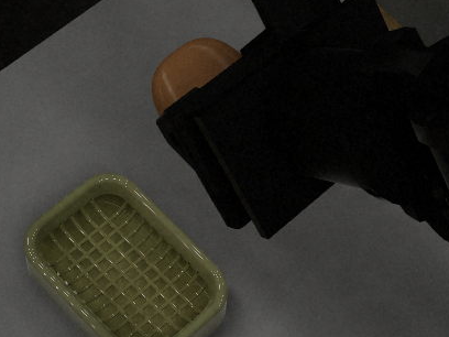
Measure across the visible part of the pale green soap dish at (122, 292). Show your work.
Actual size: about 9.0 cm
Edge pixels: (73, 323), (177, 225)
Size in the image = sqrt((177 - 73)^2 + (323 - 225)^2) = 143 px
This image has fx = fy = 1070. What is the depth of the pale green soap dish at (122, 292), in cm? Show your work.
Distance from the camera = focal length * actual size / size in the image = 1070 * 9.0 / 143 = 67.3 cm
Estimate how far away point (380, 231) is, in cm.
73.5
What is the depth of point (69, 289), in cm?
66.9
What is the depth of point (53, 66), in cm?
76.4
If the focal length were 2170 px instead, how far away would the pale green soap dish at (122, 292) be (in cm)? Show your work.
Distance from the camera = focal length * actual size / size in the image = 2170 * 9.0 / 143 = 136.6 cm
